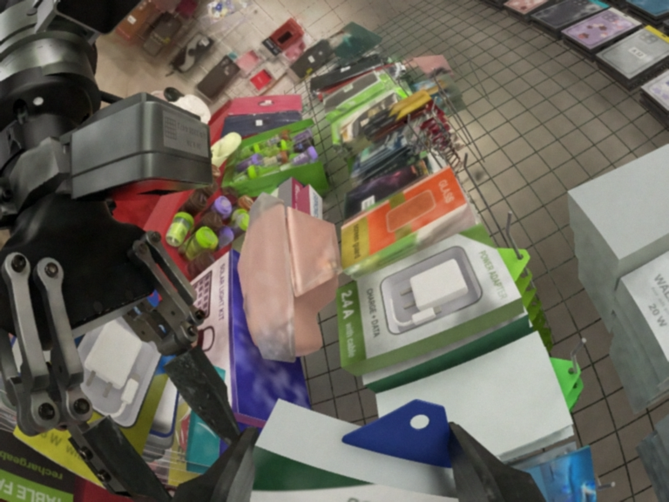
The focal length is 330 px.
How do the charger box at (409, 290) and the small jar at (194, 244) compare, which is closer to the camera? charger box
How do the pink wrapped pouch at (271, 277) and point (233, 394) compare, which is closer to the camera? point (233, 394)
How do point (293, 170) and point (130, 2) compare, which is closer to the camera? point (130, 2)
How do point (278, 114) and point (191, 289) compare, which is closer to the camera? point (191, 289)
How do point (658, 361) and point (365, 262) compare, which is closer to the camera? point (658, 361)
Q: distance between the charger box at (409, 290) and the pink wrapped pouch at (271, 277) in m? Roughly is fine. 0.18
